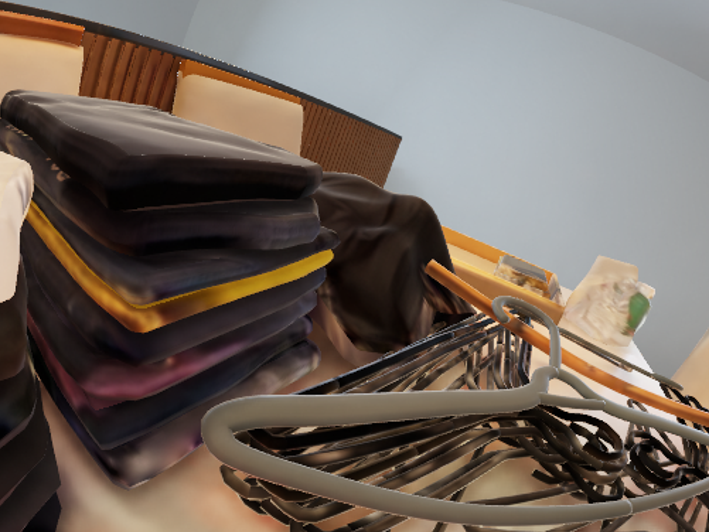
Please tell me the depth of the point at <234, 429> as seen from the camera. 0.134 m
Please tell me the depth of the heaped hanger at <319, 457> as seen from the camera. 0.146 m
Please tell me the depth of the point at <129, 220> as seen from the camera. 0.128 m
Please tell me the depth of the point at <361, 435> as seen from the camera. 0.162 m
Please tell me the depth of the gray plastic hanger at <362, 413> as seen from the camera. 0.161 m
